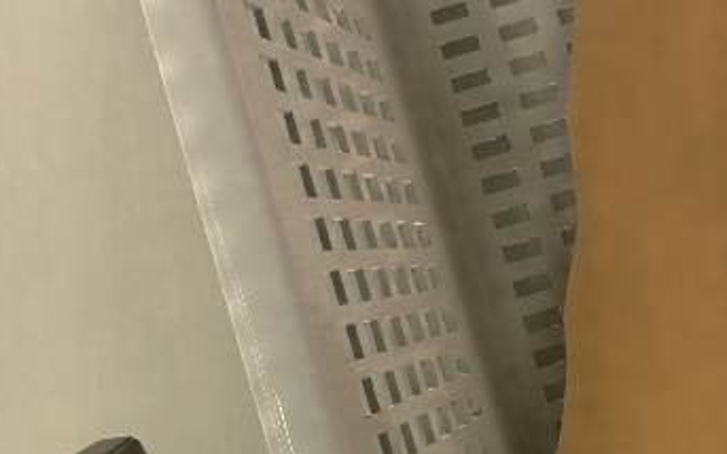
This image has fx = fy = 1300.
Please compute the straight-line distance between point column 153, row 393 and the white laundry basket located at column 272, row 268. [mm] 121
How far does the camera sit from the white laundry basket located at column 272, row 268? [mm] 222
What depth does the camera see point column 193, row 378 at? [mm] 331
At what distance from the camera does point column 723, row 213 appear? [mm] 245
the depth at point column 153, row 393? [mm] 332
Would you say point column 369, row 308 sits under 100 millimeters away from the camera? no
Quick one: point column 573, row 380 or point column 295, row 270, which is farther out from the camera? point column 573, row 380
